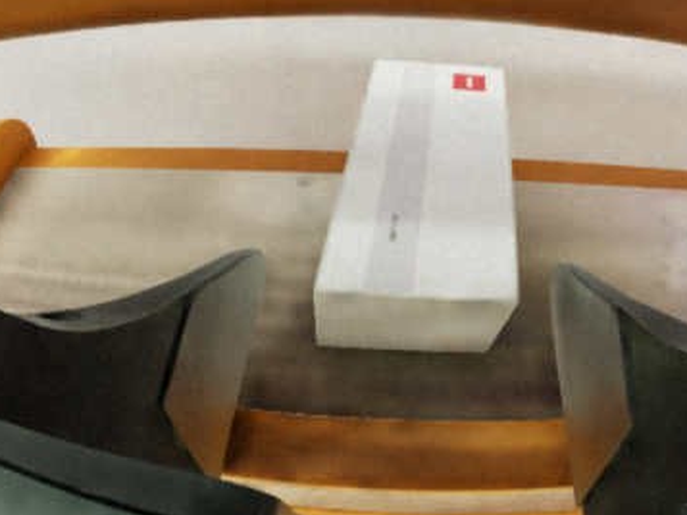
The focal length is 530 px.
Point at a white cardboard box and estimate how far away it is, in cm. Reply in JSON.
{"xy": [389, 260], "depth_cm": 13.8}
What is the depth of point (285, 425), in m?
0.132
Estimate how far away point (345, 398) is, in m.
0.147
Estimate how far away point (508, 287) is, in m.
0.135
